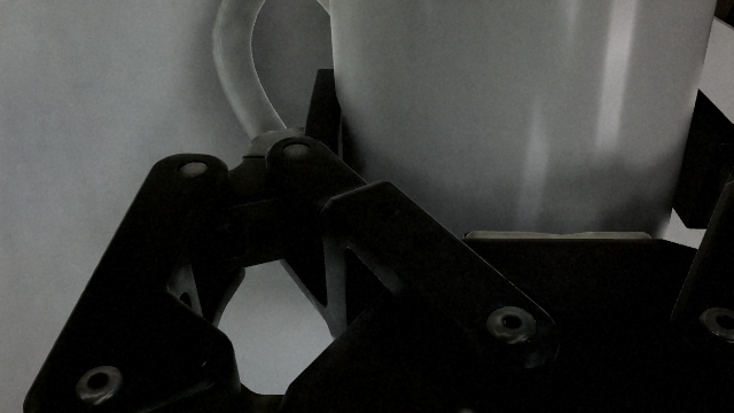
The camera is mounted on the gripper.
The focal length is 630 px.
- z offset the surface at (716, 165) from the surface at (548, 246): 2.9 cm
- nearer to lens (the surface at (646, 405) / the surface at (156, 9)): The surface at (646, 405)
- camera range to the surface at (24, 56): 20.2 cm
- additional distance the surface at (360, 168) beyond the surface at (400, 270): 4.7 cm
